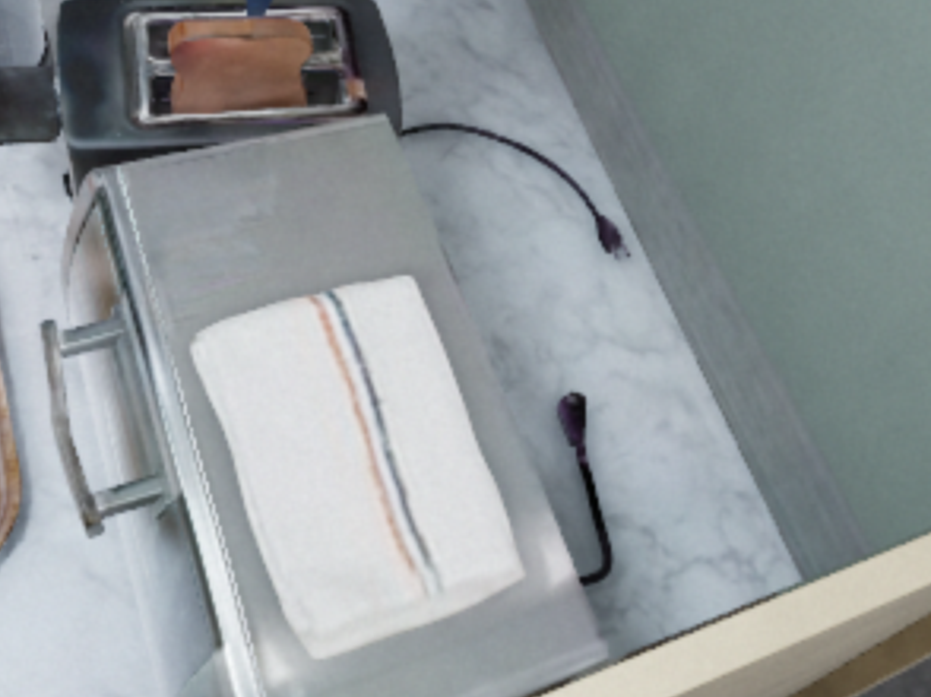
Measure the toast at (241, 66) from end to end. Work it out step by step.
Real size ≈ 8.2 cm
Endpoints: (174, 66), (304, 66)
Size in pixels = 304 − 174 = 130 px
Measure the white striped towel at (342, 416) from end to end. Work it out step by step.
Real size ≈ 20.3 cm
Endpoints: (301, 298), (415, 626)
Size in pixels = √((415 − 301)² + (626 − 298)²) = 347 px
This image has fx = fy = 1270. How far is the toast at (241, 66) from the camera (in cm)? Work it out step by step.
Depth = focal length × real size / size in pixels = 1270 × 8.2 / 130 = 80.1 cm
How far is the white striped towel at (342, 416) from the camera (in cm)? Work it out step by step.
Depth = focal length × real size / size in pixels = 1270 × 20.3 / 347 = 74.3 cm
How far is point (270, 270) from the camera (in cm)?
77.6
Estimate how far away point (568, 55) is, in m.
1.176
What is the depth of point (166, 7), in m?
0.927
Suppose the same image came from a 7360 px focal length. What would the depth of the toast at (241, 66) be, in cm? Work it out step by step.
Depth = focal length × real size / size in pixels = 7360 × 8.2 / 130 = 464.2 cm
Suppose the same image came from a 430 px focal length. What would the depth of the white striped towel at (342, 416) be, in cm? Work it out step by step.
Depth = focal length × real size / size in pixels = 430 × 20.3 / 347 = 25.2 cm
